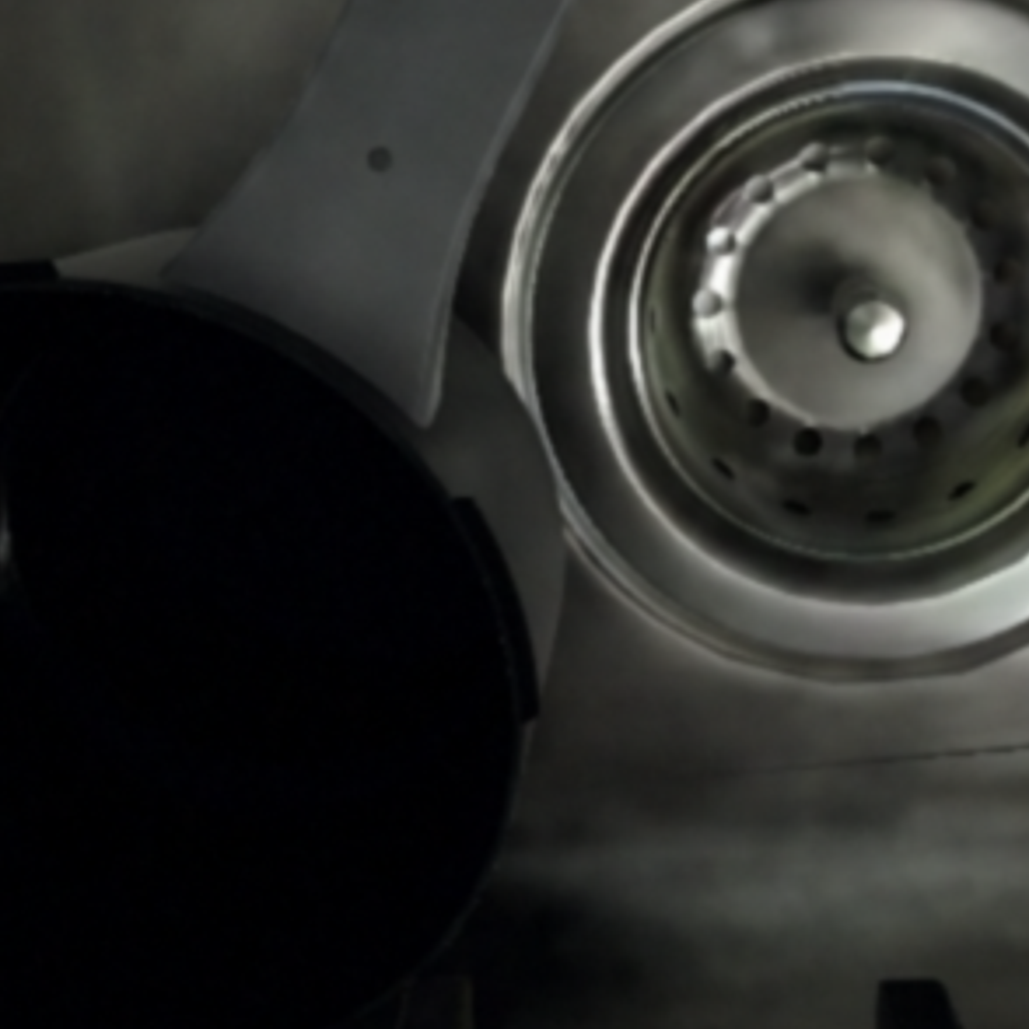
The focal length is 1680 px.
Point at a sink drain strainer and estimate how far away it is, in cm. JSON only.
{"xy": [873, 271], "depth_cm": 30.3}
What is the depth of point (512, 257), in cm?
27.5
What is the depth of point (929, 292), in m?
0.304
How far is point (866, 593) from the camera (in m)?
0.292
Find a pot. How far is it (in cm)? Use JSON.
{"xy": [166, 719], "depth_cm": 30.5}
